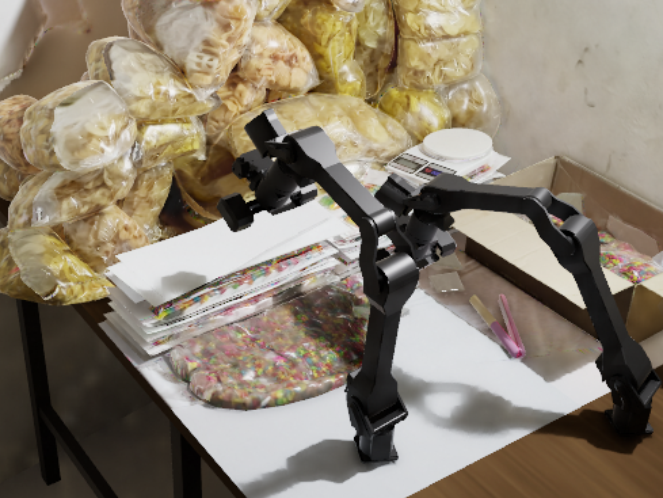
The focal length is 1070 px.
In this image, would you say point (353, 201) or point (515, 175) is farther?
point (515, 175)

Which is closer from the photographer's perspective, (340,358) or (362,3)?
(340,358)

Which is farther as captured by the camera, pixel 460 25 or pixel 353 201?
pixel 460 25

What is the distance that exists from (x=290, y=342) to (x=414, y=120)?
0.715m

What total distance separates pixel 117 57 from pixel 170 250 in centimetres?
49.2

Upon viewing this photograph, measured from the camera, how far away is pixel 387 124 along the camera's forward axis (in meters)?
2.455

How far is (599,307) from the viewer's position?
1.881 m

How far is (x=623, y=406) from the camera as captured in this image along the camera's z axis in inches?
75.28

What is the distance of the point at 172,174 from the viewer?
8.032 feet

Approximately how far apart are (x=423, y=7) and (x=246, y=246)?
76.7 cm

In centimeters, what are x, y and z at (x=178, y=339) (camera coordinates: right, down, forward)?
(-29.6, 17.6, 206.0)

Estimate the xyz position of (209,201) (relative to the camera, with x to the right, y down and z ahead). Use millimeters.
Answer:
(-272, -106, 2385)

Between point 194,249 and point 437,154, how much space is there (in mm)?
626

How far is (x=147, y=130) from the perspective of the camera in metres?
2.289

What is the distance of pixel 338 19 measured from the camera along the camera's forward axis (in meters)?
2.426

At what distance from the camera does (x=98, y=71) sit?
90.82 inches

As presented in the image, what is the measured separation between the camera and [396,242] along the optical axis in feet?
5.575
